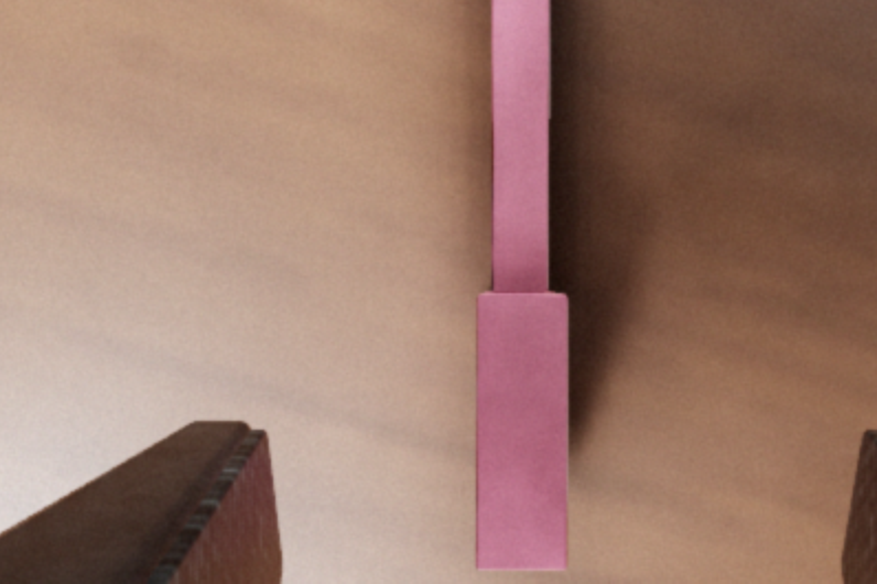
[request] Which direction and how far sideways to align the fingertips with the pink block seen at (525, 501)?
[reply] 3 mm left
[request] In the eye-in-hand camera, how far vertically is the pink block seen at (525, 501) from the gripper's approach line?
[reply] 10 mm down
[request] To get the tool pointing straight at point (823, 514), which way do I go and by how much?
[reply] 32 mm right, 35 mm down
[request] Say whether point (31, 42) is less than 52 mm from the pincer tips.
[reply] no
